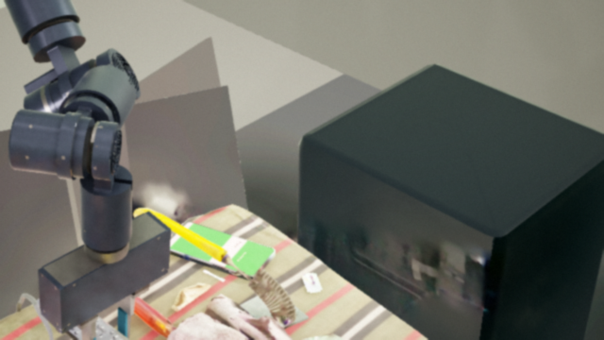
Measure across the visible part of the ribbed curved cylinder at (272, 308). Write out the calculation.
Actual size ≈ 8.1 cm
Edges: (248, 283), (290, 326)
Size in pixels = sqrt((290 - 248)^2 + (326 - 283)^2) = 60 px
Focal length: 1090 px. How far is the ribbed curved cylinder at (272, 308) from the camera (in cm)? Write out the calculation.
Distance = focal length * actual size / size in pixels = 1090 * 8.1 / 60 = 147.2 cm
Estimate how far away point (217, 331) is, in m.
1.444
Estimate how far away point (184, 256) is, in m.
1.612
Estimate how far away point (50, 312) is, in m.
1.245
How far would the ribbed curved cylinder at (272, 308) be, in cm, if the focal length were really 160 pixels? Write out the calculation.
Distance = focal length * actual size / size in pixels = 160 * 8.1 / 60 = 21.6 cm
